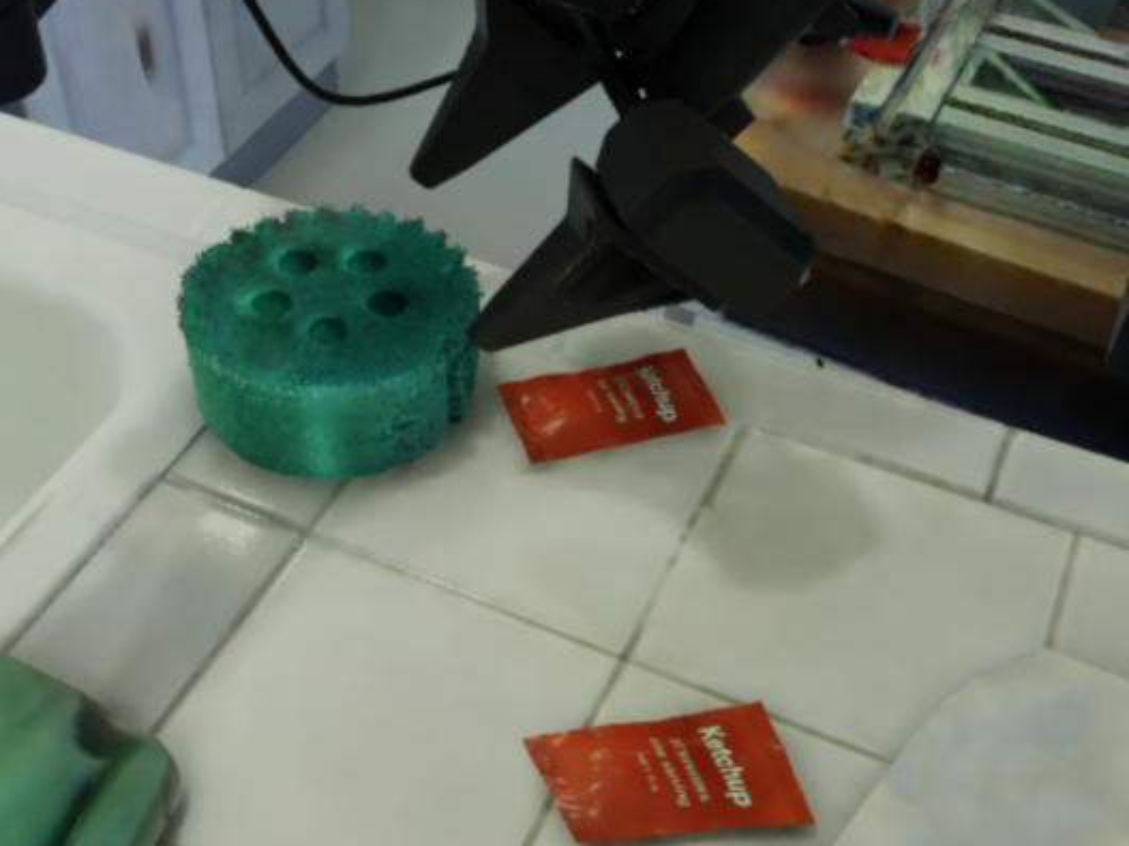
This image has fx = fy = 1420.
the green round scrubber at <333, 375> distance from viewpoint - 45.2 centimeters.
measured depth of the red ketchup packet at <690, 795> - 38.3 centimeters.
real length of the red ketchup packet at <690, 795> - 6.6 centimeters.
